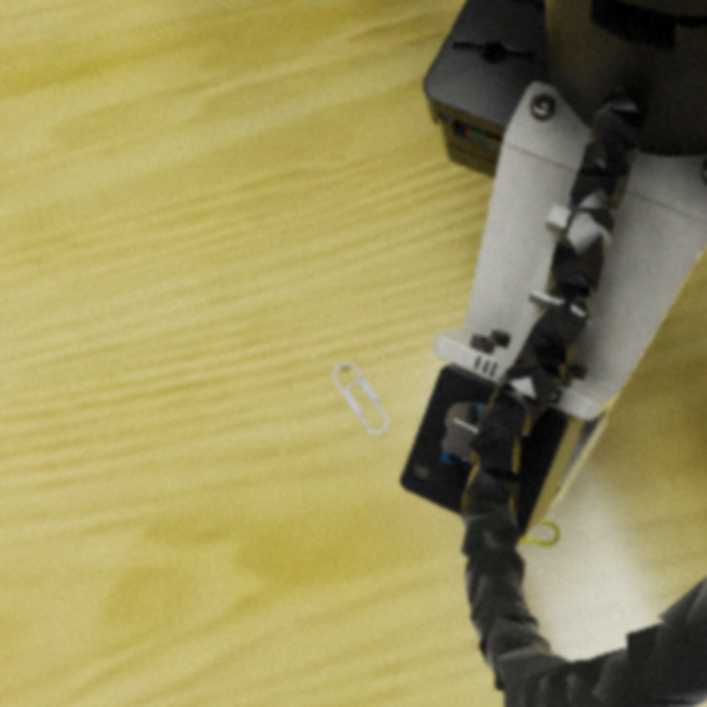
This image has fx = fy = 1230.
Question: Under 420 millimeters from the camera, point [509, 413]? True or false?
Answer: true

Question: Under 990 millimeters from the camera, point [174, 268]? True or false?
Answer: true

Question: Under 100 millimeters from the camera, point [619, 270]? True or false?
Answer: false

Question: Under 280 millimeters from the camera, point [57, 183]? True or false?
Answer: false

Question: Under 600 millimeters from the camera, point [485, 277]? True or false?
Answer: true

